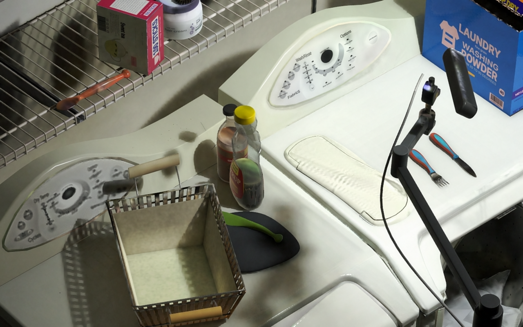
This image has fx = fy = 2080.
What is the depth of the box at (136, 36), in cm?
422.4
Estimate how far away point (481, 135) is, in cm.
454.8
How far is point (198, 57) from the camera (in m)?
4.86
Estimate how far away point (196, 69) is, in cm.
488.0
